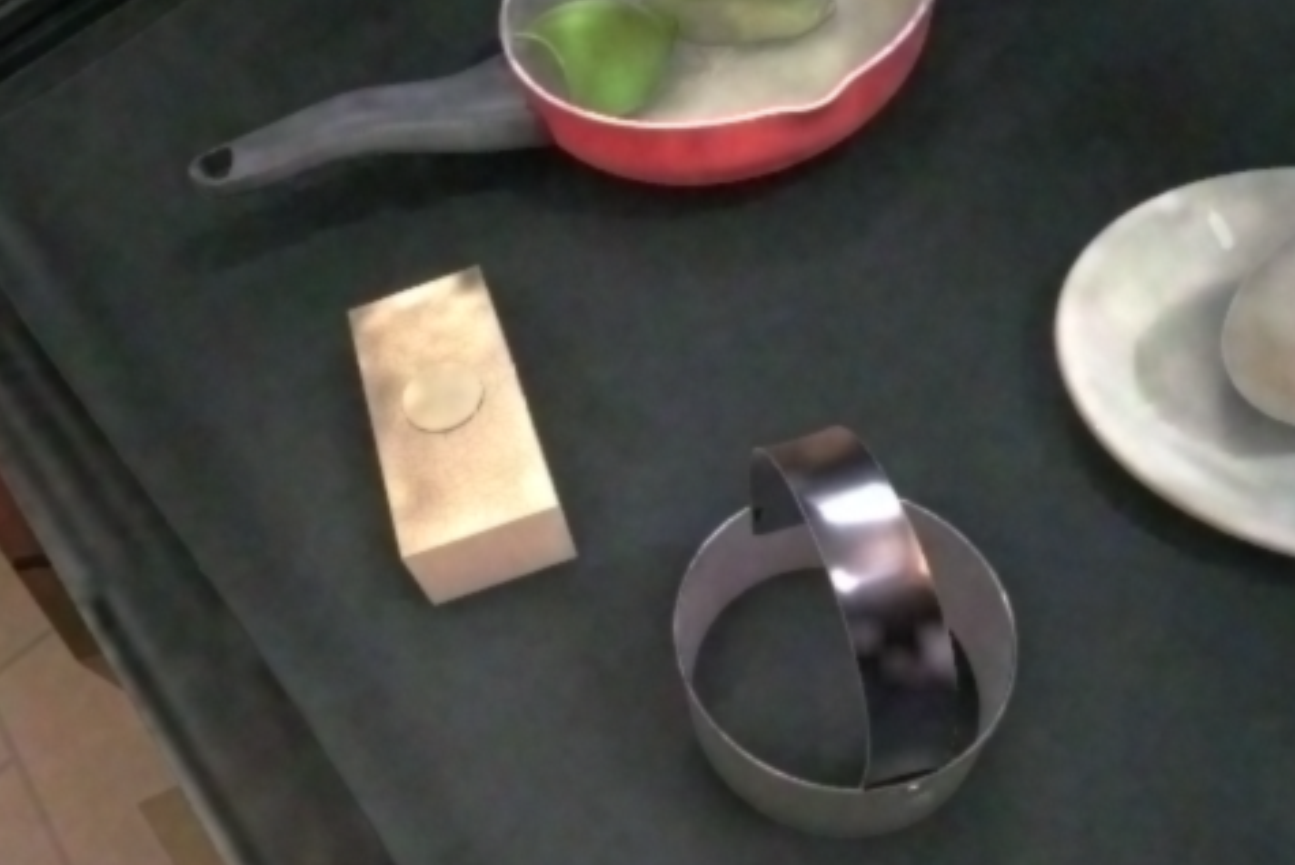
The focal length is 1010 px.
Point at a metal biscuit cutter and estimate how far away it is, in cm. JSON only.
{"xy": [862, 544], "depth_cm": 13.5}
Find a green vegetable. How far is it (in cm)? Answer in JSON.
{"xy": [606, 83], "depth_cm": 27.7}
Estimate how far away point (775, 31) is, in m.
0.29
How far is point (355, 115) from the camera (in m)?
0.26
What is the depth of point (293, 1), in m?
0.37
